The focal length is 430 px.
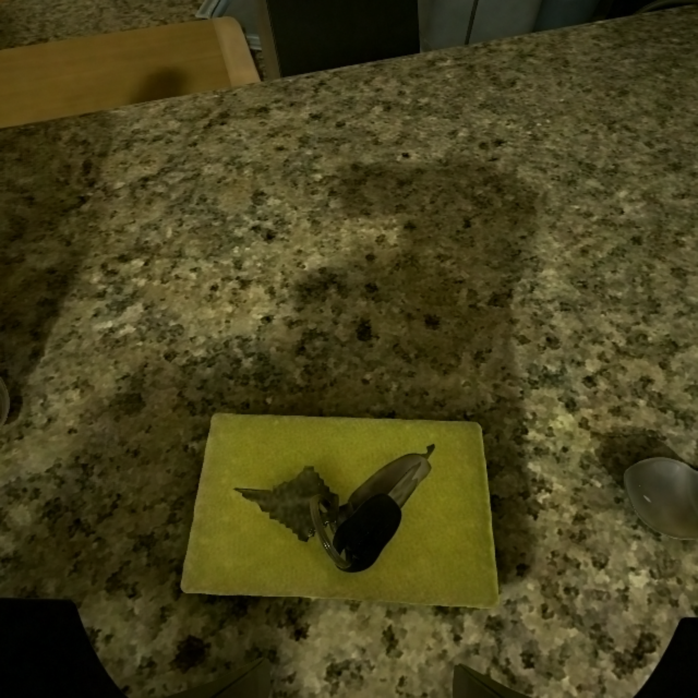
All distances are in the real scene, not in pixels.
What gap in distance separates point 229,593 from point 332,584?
37 millimetres

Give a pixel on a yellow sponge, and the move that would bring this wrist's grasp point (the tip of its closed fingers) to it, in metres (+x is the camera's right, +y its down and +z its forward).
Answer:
(446, 553), offset (0.033, -0.026, 0.025)

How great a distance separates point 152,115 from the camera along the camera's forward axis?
0.996ft

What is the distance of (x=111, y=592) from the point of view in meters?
0.17

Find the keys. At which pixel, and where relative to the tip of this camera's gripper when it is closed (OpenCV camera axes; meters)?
(371,513), offset (0.005, -0.041, 0.026)

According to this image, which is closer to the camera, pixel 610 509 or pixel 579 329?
pixel 610 509

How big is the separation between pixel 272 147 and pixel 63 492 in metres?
0.23

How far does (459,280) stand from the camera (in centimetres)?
24.0

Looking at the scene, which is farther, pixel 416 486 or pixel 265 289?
pixel 265 289

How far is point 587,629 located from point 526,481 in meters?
0.06

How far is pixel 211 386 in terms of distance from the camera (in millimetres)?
211

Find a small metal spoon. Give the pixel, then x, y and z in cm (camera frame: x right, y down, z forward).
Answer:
(669, 496), at (13.5, 6.2, 18.1)

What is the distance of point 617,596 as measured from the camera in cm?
17.1

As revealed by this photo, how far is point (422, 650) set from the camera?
16.3cm

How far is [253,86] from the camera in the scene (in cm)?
31.9

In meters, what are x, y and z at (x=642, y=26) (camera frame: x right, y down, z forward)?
(0.246, -0.269, 0.359)

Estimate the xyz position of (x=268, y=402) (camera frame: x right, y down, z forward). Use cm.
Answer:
(-3.9, 2.6, 20.7)

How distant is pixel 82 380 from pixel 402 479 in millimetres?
163

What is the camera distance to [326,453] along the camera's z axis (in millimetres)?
177
